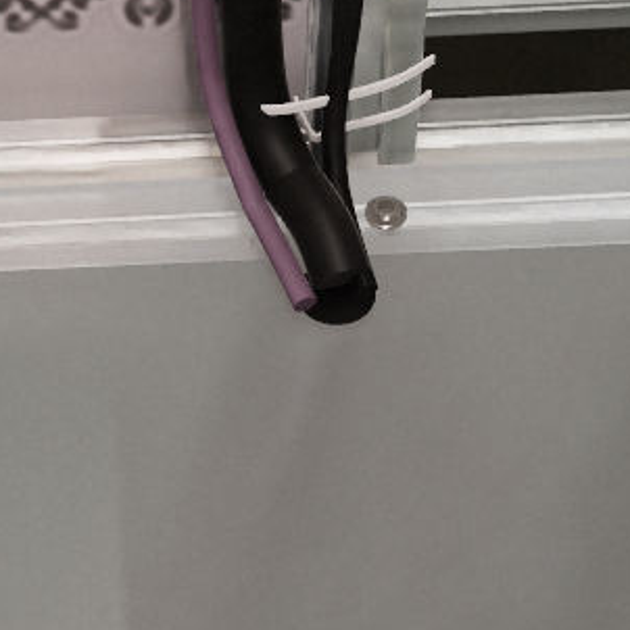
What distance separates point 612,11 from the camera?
116.8cm

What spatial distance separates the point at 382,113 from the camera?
1.071 metres

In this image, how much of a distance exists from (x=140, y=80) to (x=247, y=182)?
0.054 meters

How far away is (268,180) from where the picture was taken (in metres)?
1.059

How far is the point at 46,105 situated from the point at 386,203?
10.3 cm

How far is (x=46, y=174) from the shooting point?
3.574 feet

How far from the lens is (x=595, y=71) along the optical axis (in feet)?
7.189

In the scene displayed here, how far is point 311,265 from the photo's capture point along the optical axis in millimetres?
1048

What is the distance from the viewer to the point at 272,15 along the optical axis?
103.3cm

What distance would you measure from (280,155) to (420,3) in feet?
0.187

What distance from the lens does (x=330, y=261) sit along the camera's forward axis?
104.4 cm

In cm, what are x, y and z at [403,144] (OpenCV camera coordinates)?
(2.5, -4.8, 109.0)

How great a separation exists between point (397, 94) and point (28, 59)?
0.105 m

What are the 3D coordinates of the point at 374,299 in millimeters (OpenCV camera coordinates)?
(16, -4, 1059)

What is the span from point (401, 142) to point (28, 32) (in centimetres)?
11.0

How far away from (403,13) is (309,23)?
3.8 cm

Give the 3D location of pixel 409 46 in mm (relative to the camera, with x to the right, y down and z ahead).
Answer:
(26, -74, 1059)

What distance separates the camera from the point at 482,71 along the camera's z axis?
2188 mm
